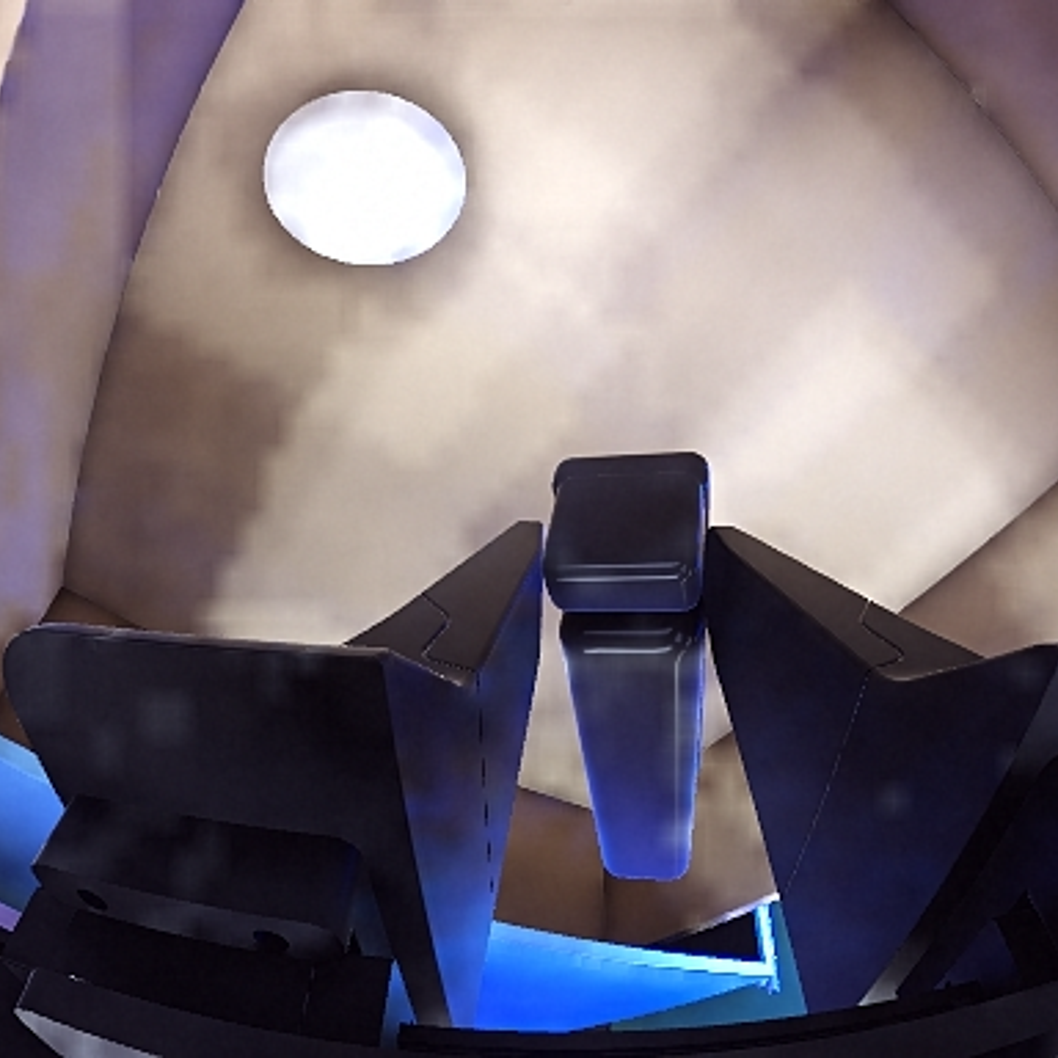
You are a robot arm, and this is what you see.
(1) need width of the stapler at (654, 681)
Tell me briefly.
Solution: The span of the stapler at (654, 681) from edge to edge is 2.2 cm.
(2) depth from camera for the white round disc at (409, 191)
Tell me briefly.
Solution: The z-distance from the camera to the white round disc at (409, 191) is 16.0 cm.
